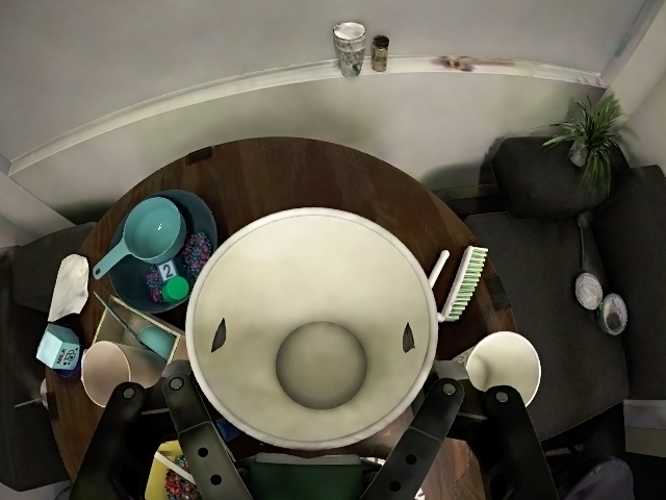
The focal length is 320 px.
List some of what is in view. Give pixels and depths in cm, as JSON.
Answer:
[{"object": "small plant", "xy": [578, 156], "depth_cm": 96.9}, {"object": "teal measuring cup", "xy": [146, 240], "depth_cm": 42.8}, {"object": "teal scoop", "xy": [158, 338], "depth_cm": 34.9}, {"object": "light blue box", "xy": [53, 351], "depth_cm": 33.8}]

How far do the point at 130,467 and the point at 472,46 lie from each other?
114.8cm

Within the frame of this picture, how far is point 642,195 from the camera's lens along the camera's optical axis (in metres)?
0.841

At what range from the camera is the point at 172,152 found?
3.372ft

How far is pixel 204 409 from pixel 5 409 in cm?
139.5

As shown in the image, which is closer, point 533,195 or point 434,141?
point 533,195

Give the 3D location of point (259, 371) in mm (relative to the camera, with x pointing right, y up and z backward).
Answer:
(-39, -65, -163)

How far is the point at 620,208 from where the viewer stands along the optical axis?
97.3 centimetres

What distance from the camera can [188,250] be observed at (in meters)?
0.445

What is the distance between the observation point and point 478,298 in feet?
1.341

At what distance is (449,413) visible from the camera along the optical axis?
8.7 cm

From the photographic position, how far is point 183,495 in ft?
0.991

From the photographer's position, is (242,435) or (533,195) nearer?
(242,435)

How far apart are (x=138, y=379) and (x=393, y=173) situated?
45.0 cm

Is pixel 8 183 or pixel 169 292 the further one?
pixel 8 183

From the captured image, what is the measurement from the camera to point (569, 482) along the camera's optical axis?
2.522 feet

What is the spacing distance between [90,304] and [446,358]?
21.75 inches

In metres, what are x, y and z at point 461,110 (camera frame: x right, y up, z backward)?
(0.461, 0.498, -1.026)
